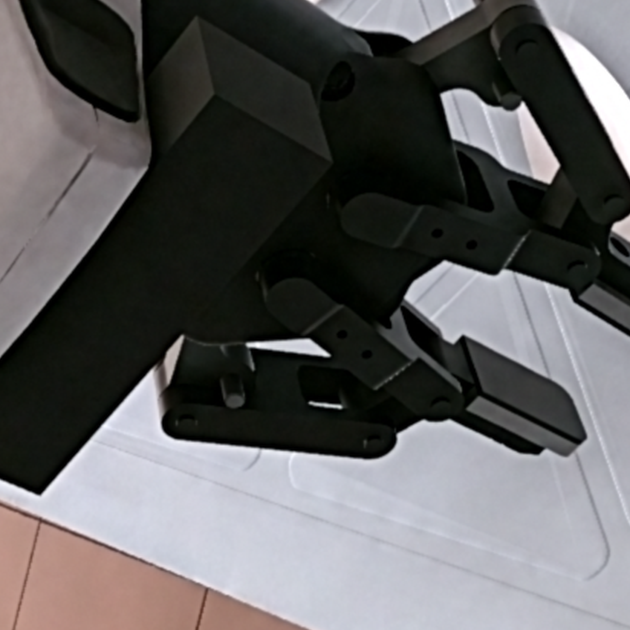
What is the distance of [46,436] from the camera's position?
0.328m

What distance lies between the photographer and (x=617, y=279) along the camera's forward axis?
1.382 ft

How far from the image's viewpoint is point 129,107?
29.4cm

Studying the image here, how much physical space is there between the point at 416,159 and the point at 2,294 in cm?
12.1

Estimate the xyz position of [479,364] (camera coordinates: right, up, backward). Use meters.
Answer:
(0.041, -0.012, -0.442)

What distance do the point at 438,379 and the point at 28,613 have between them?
1591mm

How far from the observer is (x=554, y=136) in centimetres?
38.6

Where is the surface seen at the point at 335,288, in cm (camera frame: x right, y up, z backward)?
(0.5, 0.6, -40.1)

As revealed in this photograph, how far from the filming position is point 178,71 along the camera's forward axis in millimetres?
303

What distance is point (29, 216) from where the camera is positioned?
28.5 centimetres

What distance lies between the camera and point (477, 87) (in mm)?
384

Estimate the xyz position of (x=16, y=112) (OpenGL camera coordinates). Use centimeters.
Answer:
(-4.8, 3.2, -28.5)

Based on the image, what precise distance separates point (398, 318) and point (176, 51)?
133 mm

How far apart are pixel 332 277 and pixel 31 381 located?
10.1 cm

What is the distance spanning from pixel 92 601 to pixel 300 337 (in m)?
1.506

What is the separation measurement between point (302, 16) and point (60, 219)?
10.0 cm

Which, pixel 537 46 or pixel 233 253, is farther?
pixel 537 46

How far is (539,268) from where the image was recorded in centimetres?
40.9

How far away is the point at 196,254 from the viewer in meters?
0.308
